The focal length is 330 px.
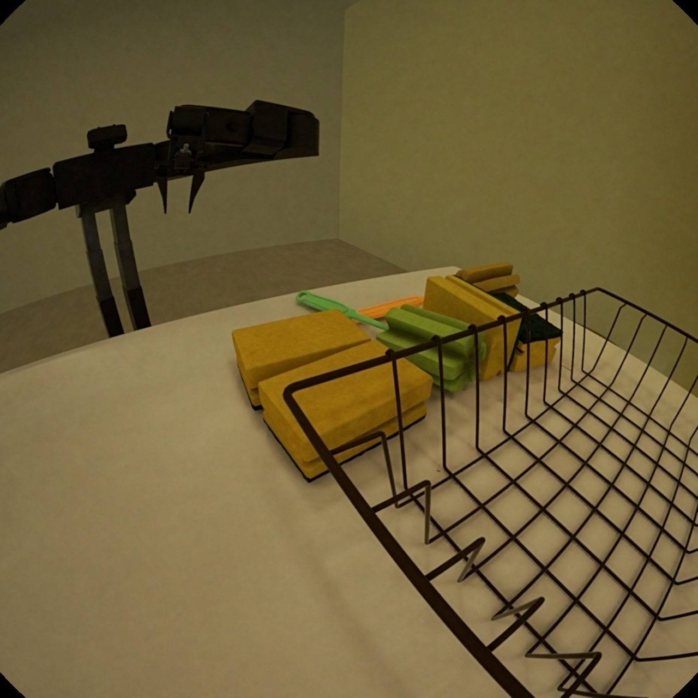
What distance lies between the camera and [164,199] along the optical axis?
492 mm

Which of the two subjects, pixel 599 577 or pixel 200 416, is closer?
pixel 599 577

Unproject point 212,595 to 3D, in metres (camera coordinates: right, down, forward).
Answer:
(-0.068, 0.123, 0.121)

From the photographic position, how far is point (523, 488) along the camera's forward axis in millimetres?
178

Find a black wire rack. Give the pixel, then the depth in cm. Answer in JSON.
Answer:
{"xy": [435, 599], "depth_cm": 6.4}

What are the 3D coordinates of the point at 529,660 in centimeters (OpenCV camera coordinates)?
(8.6, 14.8, 8.8)

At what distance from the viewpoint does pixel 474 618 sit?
114mm

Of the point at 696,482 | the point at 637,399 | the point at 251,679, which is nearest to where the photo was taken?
the point at 251,679

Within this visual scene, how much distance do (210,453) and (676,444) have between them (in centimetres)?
40.8

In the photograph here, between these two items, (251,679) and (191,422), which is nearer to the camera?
(251,679)

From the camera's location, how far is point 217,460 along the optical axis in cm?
19.8

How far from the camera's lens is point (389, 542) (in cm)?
8.0

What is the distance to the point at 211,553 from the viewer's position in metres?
0.142

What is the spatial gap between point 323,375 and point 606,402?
0.288m

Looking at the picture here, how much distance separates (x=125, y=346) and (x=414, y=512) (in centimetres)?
34.0

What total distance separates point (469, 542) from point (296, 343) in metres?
0.183

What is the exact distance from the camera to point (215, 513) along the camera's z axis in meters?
0.164

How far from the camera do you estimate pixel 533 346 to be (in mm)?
279
